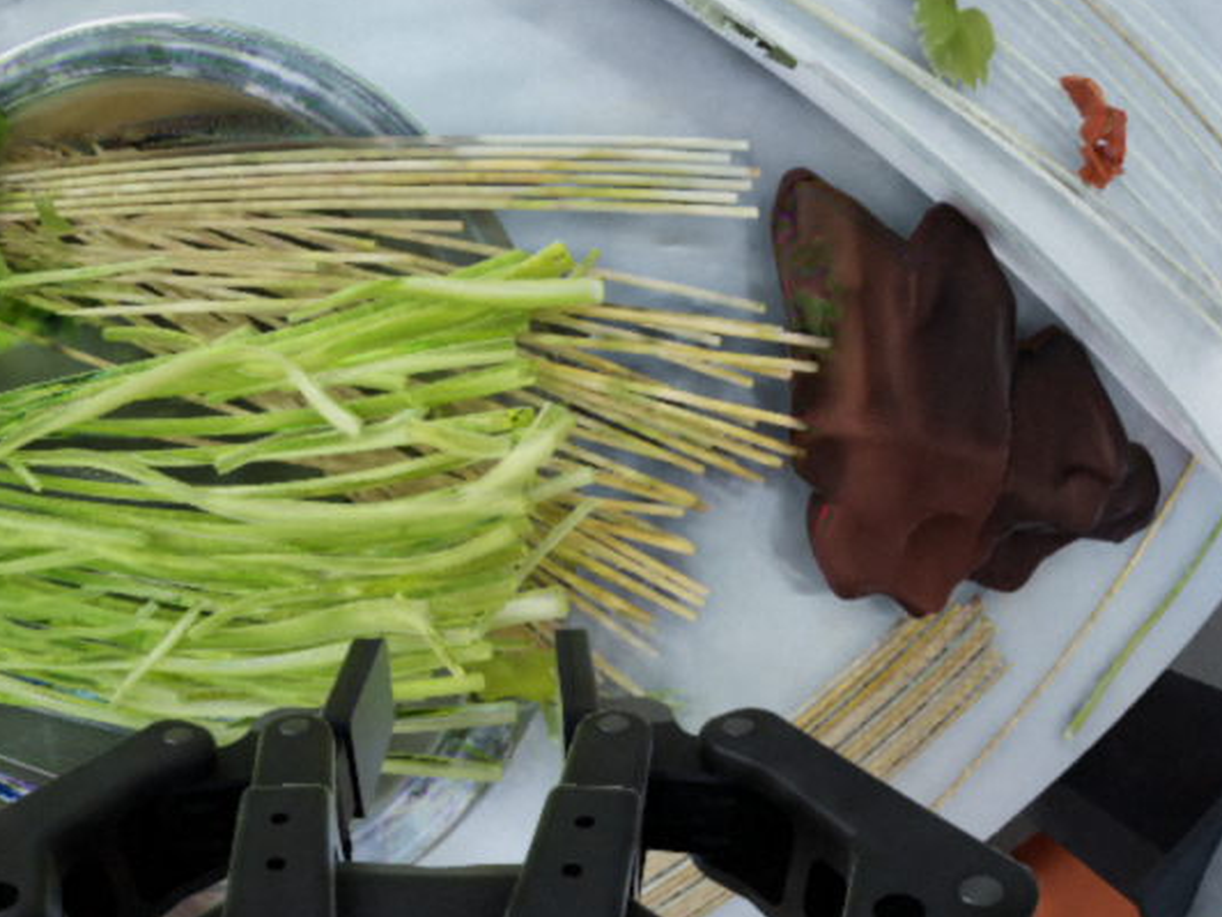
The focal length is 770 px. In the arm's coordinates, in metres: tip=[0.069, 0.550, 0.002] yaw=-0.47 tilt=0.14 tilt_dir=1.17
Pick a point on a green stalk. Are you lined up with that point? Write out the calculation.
Green stalk: pixel (249, 573)
Spot straight below the gripper: (487, 610)
Error right in the picture ≈ -0.071 m
Error up in the picture ≈ 0.010 m
Picture right, in the arm's axes = (cos(yaw), sin(yaw)) = (cos(-0.47), sin(-0.47)) = (0.892, -0.453)
Picture up, in the arm's axes = (-sin(yaw), cos(yaw)) = (0.453, 0.892)
Move = error right * picture right + error up * picture up = -0.071 * (0.892, -0.453) + 0.010 * (0.453, 0.892) = (-0.059, 0.041) m
New position = tip + move = (0.069, 0.550) + (-0.059, 0.041) = (0.010, 0.591) m
Distance to move = sqrt((-0.059)^2 + 0.041^2) = 0.072 m
Lined up (within 0.02 m)? 0.072 >= 0.02, so no
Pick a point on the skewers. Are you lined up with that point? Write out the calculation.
Skewers: pixel (318, 272)
Spot straight below the gripper: (487, 610)
Error right in the picture ≈ -0.060 m
Error up in the picture ≈ 0.109 m
Picture right, in the arm's axes = (cos(yaw), sin(yaw)) = (cos(-0.47), sin(-0.47)) = (0.892, -0.453)
Picture up, in the arm's axes = (-sin(yaw), cos(yaw)) = (0.453, 0.892)
Move = error right * picture right + error up * picture up = -0.060 * (0.892, -0.453) + 0.109 * (0.453, 0.892) = (-0.004, 0.124) m
New position = tip + move = (0.069, 0.550) + (-0.004, 0.124) = (0.065, 0.674) m
Distance to move = sqrt((-0.004)^2 + 0.124^2) = 0.124 m
Lined up (within 0.02 m)? 0.124 >= 0.02, so no
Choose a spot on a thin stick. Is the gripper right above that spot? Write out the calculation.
Thin stick: pixel (90, 159)
Spot straight below the gripper: (487, 610)
Error right in the picture ≈ -0.163 m
Error up in the picture ≈ 0.166 m
Picture right, in the arm's axes = (cos(yaw), sin(yaw)) = (cos(-0.47), sin(-0.47)) = (0.892, -0.453)
Picture up, in the arm's axes = (-sin(yaw), cos(yaw)) = (0.453, 0.892)
Move = error right * picture right + error up * picture up = -0.163 * (0.892, -0.453) + 0.166 * (0.453, 0.892) = (-0.070, 0.222) m
New position = tip + move = (0.069, 0.550) + (-0.070, 0.222) = (-0.001, 0.772) m
Distance to move = sqrt((-0.070)^2 + 0.222^2) = 0.233 m
Lined up (within 0.02 m)? 0.233 >= 0.02, so no
